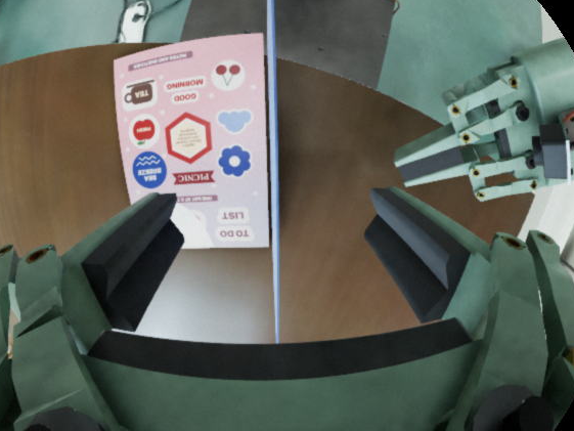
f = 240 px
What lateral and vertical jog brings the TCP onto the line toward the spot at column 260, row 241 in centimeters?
left 1.0 and down 8.9
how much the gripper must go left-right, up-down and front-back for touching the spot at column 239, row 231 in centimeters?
left 3.1, down 7.8 and forward 12.9
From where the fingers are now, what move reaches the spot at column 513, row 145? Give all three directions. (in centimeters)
right 15.6, up 4.3 and forward 0.8
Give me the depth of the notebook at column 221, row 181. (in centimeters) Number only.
23.0
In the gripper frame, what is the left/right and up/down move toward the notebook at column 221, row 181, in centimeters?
left 4.7 and down 2.4
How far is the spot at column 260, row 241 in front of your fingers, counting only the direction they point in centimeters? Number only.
12.9
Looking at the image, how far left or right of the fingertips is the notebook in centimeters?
left 4.7
